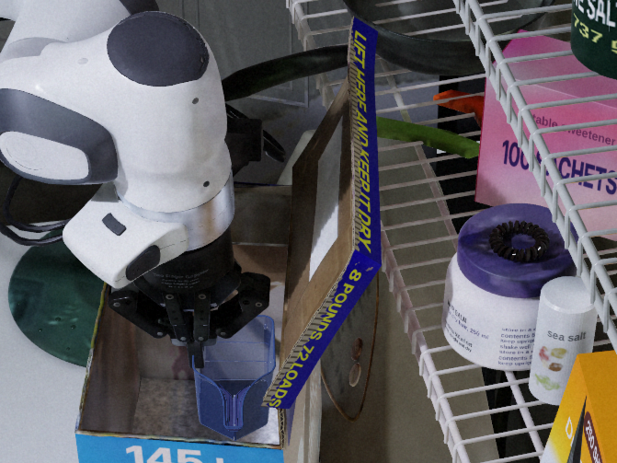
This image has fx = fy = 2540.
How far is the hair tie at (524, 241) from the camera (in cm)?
186.3
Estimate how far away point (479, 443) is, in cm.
213.5
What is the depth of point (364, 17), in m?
2.148
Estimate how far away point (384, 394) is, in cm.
215.2
